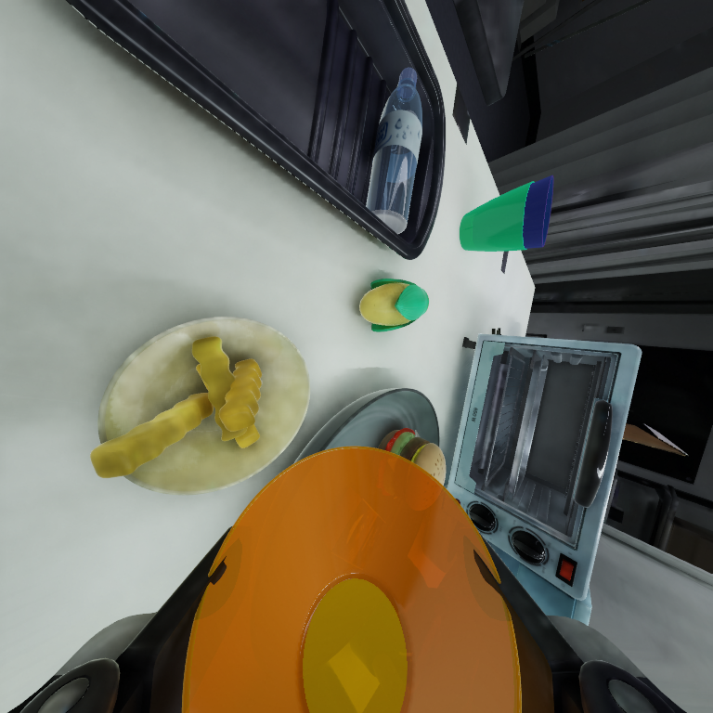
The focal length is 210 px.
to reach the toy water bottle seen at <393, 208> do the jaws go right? yes
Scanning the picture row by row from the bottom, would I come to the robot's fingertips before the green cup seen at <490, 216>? Yes.
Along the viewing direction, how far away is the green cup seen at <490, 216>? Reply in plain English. The green cup seen at <490, 216> has a depth from the camera of 11 inches.
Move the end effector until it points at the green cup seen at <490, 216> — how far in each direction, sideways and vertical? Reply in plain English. The alignment correction needed for the green cup seen at <490, 216> in the tool frame is 7 inches right and 11 inches up.
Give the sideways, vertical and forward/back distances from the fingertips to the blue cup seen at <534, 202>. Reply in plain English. In the tool frame, the blue cup seen at <534, 202> is offset from the fingertips by 8 inches right, 10 inches up and 5 inches forward.
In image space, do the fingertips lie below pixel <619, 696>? No.
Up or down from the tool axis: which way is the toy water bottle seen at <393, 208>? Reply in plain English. In the gripper's own frame, the vertical direction toward the toy water bottle seen at <393, 208> is up.
